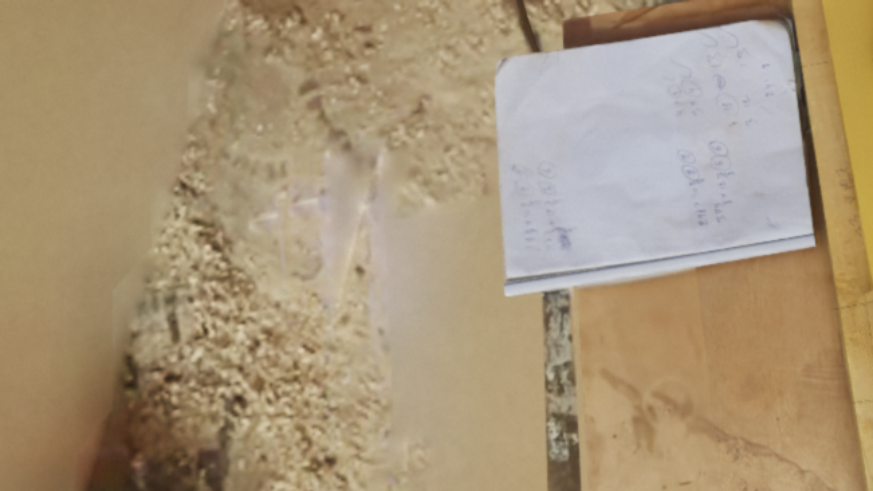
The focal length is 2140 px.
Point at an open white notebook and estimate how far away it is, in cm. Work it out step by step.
Pixel: (620, 162)
Opposite edges: (498, 177), (800, 133)
Apparent size = sqrt((800 - 498)^2 + (177 - 133)^2) = 305 px
Actual size: about 23.3 cm
Distance = focal length * actual size / apparent size = 2140 * 23.3 / 305 = 163.5 cm
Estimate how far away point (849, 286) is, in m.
1.57
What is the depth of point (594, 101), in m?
1.65
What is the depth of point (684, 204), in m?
1.62
